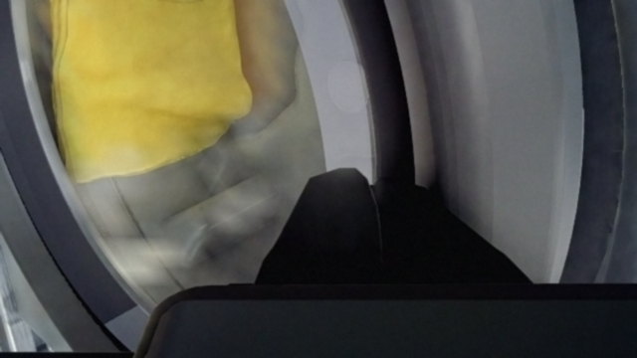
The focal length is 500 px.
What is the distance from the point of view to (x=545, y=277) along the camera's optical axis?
0.084 m

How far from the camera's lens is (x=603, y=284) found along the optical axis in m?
0.021

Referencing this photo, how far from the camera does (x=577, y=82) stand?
80 mm

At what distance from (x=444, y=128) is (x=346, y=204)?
18mm

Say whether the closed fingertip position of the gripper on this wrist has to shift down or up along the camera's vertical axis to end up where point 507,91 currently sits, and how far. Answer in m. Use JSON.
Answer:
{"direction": "up", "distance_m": 0.017}

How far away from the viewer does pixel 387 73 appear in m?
0.096

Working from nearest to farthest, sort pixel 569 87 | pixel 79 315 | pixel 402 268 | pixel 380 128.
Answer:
pixel 402 268 → pixel 569 87 → pixel 380 128 → pixel 79 315

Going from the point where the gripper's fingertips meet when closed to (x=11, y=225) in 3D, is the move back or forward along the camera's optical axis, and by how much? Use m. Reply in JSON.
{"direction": "forward", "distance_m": 0.130}

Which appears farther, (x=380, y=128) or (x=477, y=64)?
(x=380, y=128)

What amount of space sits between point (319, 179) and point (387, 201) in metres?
0.012

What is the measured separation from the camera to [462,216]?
0.075 m

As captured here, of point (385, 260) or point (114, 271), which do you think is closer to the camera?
point (385, 260)

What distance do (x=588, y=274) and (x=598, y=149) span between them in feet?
0.100

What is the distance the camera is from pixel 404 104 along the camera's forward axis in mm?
96

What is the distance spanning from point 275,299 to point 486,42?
59 mm

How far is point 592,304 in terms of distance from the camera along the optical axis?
0.020m

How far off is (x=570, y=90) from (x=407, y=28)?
2.7 centimetres

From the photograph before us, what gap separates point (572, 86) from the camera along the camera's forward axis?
0.256 ft

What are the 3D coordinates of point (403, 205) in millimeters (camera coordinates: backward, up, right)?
(-74, -4, 12)

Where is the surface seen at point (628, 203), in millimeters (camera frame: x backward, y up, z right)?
(-87, -4, 53)

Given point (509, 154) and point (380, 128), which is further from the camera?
point (380, 128)

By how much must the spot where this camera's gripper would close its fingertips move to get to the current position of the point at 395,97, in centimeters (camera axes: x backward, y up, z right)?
(-0.5, 2.0, 0.8)

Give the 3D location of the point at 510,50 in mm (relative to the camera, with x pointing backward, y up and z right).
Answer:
(-69, 18, 26)

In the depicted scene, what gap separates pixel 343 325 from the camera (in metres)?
0.019

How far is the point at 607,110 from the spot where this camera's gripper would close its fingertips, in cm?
5.9

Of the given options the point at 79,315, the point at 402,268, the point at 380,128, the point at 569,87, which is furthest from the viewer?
the point at 79,315
